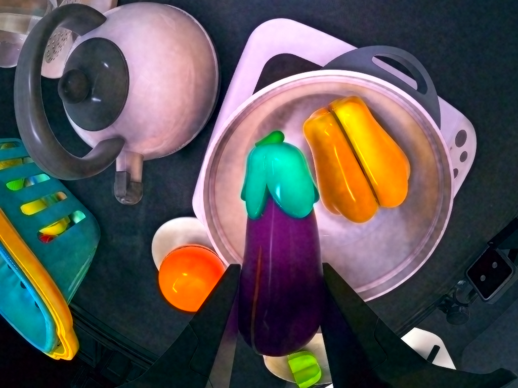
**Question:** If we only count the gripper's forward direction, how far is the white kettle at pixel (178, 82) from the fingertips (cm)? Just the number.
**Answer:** 7.9

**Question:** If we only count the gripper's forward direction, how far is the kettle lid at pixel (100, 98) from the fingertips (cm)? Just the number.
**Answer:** 5.7

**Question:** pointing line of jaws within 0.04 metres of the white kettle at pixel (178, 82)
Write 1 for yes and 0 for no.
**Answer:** 0

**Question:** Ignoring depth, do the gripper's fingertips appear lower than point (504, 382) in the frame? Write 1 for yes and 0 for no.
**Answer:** 0

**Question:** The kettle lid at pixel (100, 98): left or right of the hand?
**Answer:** left

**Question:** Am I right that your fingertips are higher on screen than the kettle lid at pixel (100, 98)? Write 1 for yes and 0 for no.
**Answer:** 0

